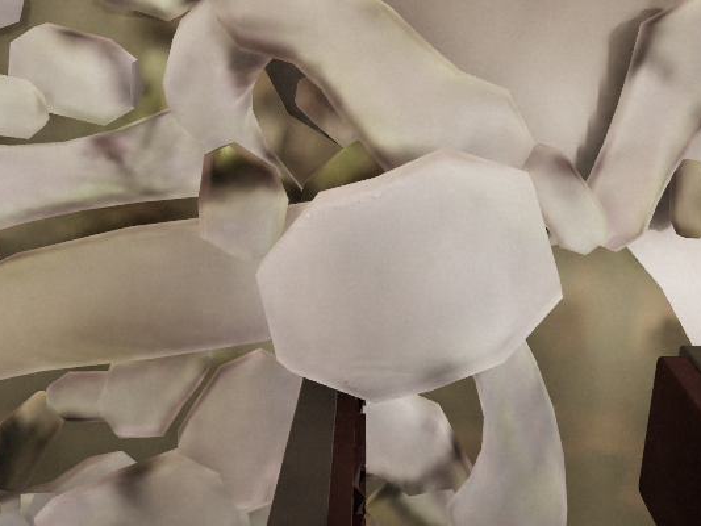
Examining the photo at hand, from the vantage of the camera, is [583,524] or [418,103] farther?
[583,524]

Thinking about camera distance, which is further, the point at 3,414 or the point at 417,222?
the point at 3,414

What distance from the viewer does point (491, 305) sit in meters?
0.065

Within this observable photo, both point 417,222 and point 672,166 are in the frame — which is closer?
point 417,222

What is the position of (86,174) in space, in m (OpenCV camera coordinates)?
(-0.034, -0.012, 0.102)

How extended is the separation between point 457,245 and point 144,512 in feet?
0.195

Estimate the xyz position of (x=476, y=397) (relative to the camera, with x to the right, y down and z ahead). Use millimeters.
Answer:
(19, 21, 118)

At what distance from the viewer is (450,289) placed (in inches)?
2.53

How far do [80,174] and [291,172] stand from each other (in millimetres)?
31

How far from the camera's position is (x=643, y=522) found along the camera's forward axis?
4.51 inches

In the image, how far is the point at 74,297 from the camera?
0.088m

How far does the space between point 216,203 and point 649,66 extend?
2.61 inches

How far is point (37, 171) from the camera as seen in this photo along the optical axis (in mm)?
101

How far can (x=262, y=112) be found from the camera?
0.389 feet

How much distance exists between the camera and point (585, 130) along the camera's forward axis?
0.119 meters

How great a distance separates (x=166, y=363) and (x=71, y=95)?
4.1 centimetres

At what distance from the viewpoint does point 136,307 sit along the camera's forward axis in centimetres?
8.8

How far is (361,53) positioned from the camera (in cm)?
8.2

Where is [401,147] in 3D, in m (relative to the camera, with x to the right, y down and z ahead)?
(0.005, -0.012, 0.082)

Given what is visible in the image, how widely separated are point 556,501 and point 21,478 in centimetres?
7.7
